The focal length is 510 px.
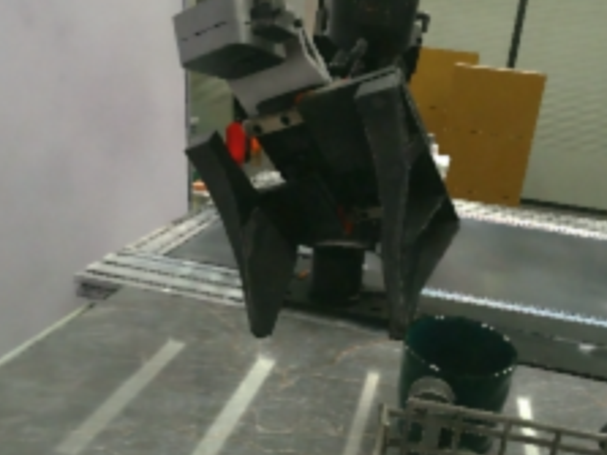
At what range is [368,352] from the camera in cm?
51.4

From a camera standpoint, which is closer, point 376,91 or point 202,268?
point 376,91

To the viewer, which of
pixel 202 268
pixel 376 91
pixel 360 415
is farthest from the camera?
pixel 202 268

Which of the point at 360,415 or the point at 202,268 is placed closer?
the point at 360,415

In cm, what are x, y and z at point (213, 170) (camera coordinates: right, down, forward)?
(-4.9, -3.3, 30.7)

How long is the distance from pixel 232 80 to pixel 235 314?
336 millimetres

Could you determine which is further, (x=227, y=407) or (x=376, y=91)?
(x=227, y=407)

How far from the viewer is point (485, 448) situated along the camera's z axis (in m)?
0.374

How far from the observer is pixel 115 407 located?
0.433 m

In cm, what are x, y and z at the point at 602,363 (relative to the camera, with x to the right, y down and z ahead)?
(32.6, 14.6, 50.2)

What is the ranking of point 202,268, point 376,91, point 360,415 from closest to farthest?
point 376,91 → point 360,415 → point 202,268

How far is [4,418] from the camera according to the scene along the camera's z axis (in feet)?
1.378

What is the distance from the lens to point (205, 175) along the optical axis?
1.023 feet

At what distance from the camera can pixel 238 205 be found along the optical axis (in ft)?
1.013

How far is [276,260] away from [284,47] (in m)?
0.128

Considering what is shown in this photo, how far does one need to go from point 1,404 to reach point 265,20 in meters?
0.376

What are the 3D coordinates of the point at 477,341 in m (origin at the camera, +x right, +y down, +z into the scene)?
(0.152, 0.098, 0.413)

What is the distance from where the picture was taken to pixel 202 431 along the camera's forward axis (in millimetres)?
407

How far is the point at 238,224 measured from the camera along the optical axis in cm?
30.8

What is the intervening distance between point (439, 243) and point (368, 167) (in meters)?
0.061

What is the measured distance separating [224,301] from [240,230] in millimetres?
314

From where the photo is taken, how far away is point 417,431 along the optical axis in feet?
1.230

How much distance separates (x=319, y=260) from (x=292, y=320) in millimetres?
75
